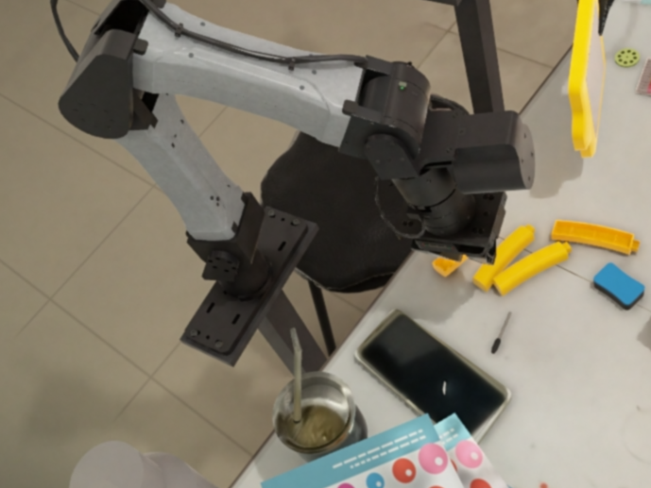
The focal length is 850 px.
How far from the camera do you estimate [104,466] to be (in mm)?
635

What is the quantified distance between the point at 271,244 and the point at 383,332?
7.66 inches

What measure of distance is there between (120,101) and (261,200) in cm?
71.0

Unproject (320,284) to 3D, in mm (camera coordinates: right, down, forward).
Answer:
(-7, 62, 1299)

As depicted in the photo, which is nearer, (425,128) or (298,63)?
(298,63)

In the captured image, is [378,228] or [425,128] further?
[378,228]

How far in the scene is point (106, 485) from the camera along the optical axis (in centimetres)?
62.7

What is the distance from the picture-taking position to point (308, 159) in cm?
140.8

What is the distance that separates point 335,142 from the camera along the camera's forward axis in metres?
0.710

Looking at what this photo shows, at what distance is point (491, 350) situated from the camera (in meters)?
0.928

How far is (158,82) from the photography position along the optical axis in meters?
0.693

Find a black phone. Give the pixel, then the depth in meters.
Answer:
(433, 362), 0.935 meters

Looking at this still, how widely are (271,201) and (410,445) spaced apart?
2.477ft

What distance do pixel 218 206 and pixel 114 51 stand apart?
0.258 meters

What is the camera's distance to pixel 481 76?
4.864 feet

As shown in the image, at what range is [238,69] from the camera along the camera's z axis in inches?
26.60

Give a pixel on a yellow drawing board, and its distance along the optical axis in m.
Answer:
[580,92], 0.839 m

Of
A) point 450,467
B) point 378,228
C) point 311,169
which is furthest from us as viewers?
point 311,169

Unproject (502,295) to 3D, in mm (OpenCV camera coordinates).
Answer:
(202, 59, 964)
